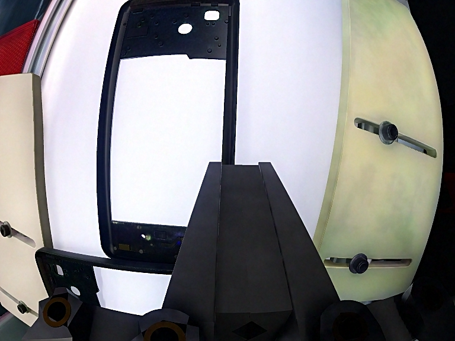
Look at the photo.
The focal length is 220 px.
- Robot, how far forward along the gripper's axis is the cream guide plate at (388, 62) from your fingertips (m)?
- 0.057m
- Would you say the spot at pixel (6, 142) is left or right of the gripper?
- Left
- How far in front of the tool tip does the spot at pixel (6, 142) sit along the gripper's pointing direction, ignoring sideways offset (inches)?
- 1.3in
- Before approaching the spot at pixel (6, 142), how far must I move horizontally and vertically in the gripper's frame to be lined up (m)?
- Left 0.173m, up 0.015m
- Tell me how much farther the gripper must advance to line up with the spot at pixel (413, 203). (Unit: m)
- 0.017m
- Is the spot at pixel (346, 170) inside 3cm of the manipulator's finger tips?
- Nope
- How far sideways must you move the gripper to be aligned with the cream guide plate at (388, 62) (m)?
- Right 0.102m
